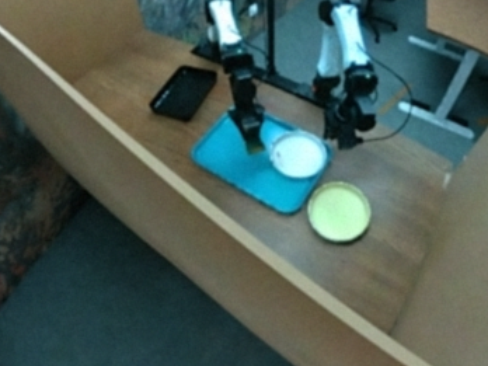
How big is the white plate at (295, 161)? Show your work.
Actual size ≈ 18.6 cm
Edge pixels: (270, 154), (326, 154)
Size in pixels = 326 - 270 = 56 px
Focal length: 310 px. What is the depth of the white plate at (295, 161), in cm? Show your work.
Depth = focal length * actual size / size in pixels = 310 * 18.6 / 56 = 103.0 cm
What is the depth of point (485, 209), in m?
0.535
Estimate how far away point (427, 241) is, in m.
0.839
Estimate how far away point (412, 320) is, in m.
0.634
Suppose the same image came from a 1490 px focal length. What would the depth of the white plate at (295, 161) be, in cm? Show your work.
Depth = focal length * actual size / size in pixels = 1490 * 18.6 / 56 = 494.9 cm
